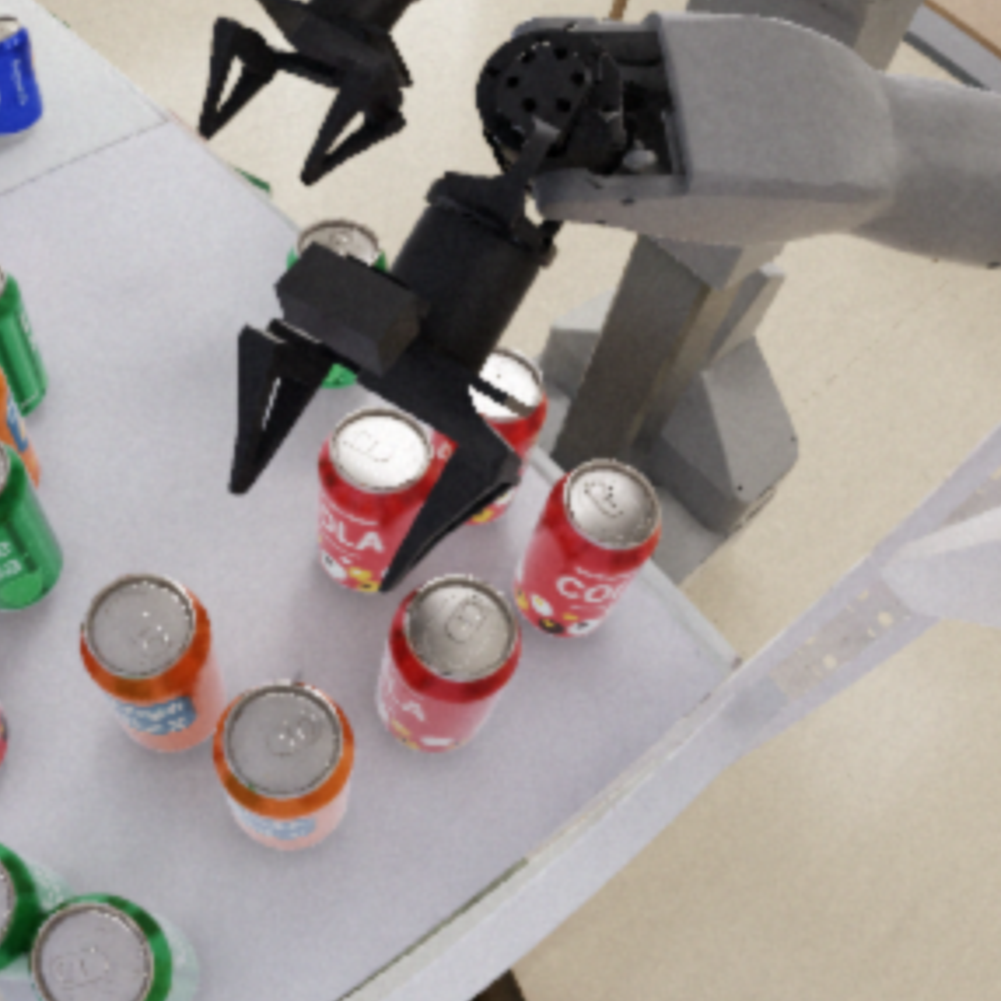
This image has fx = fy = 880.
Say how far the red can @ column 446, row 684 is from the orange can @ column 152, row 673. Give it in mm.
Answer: 136
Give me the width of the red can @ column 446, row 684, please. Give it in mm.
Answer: 62
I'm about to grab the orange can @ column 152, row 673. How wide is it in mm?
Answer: 62
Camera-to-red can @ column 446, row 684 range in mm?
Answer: 407
